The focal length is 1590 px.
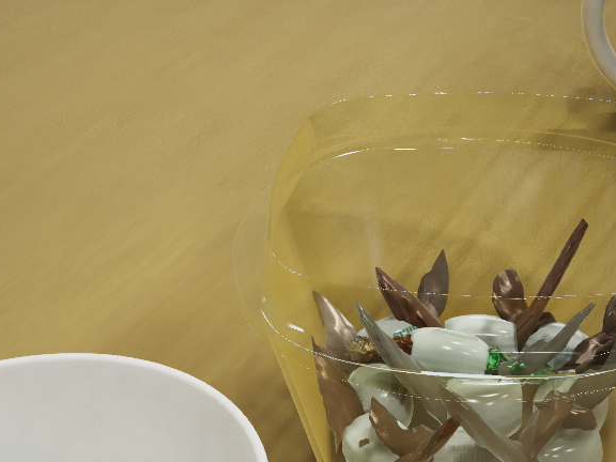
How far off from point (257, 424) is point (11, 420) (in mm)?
159

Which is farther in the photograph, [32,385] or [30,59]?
[30,59]

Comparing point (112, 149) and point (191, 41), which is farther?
point (191, 41)

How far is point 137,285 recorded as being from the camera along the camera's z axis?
52.9cm

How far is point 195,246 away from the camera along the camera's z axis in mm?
548

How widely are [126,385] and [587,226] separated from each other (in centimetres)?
19.5

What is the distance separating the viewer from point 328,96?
2.116ft

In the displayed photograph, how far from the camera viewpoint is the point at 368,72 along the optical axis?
663 mm

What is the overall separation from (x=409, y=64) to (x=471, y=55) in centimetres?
2.7

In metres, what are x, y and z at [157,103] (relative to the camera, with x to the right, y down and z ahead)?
(-0.061, -0.052, 0.648)

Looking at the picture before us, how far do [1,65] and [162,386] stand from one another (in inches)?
16.39

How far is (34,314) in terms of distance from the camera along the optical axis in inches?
20.32

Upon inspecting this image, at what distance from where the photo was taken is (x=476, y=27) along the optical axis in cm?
69.7

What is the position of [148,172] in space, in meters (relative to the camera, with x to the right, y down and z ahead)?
(-0.060, -0.022, 0.597)

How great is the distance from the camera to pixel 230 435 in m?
0.288

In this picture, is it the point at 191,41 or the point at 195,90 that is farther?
the point at 191,41

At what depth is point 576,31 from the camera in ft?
2.254
